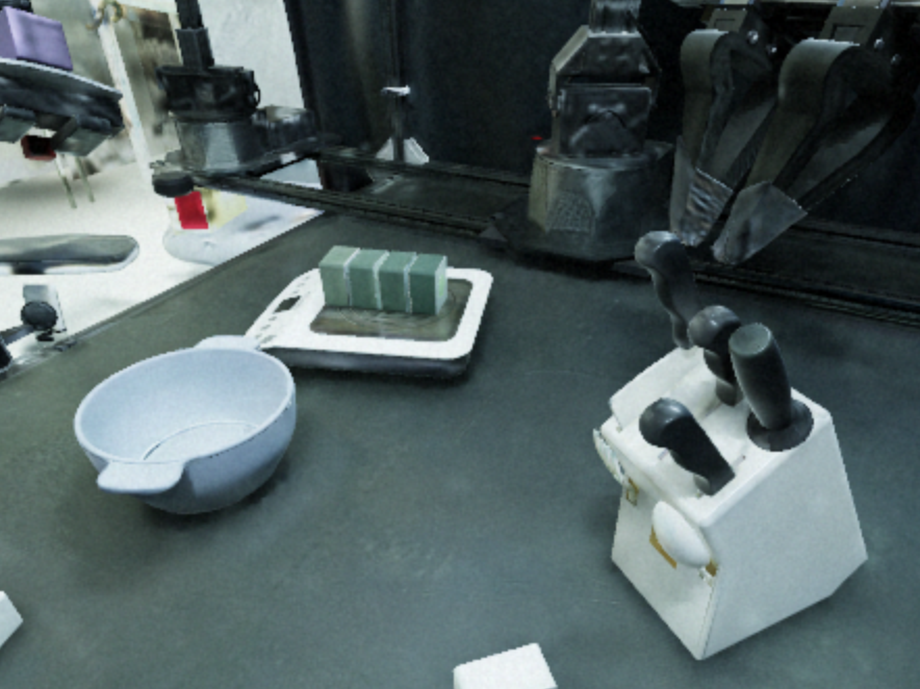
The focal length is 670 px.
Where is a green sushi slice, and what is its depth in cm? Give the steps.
Pixel: (367, 282)
Endpoints: (361, 307), (369, 250)
Apparent size = √((369 - 361)² + (307 - 250)²) = 58 px
True size ≈ 4.6 cm
Distance from the camera = focal length × true size / apparent size = 670 × 4.6 / 58 = 53.1 cm
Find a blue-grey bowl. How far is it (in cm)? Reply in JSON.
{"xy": [173, 434], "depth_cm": 44.2}
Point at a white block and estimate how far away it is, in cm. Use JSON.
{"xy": [473, 685], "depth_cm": 26.7}
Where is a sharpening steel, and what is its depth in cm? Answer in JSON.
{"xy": [762, 363], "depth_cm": 21.9}
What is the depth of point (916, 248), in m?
0.731
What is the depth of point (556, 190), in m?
0.663
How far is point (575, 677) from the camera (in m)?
0.313
